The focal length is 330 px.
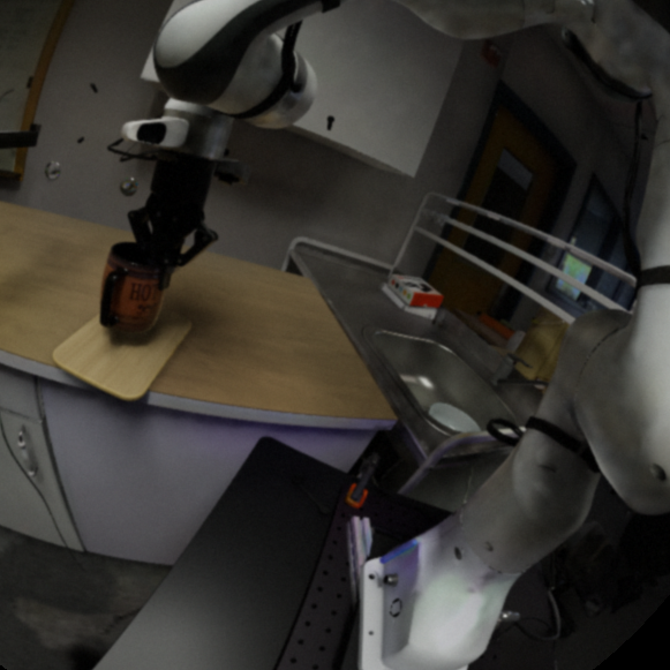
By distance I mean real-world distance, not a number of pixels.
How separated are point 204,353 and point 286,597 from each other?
1.276 ft

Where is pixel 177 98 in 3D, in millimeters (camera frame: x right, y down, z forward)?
(-125, -190, 193)

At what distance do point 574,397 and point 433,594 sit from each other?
0.224 metres

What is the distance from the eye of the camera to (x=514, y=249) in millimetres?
985

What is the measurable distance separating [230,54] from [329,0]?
8.3 centimetres

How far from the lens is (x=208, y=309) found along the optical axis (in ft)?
2.087

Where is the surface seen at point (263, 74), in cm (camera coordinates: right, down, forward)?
(-5.4, -21.2, 20.3)

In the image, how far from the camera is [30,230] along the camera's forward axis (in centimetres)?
54.7

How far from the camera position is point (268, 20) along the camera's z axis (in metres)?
0.147

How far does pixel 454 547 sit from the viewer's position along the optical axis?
267 mm

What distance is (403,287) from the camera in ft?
4.060

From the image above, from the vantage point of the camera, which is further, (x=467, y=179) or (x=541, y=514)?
(x=467, y=179)

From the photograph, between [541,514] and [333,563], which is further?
[333,563]

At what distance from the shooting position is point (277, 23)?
15.3 cm

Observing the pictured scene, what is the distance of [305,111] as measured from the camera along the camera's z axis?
0.281 metres

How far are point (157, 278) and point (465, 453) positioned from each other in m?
0.594

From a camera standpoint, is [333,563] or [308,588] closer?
[308,588]

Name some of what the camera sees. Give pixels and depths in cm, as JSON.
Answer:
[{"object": "wooden board", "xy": [134, 358], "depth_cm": 40.7}, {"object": "cup", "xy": [123, 280], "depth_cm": 34.7}]
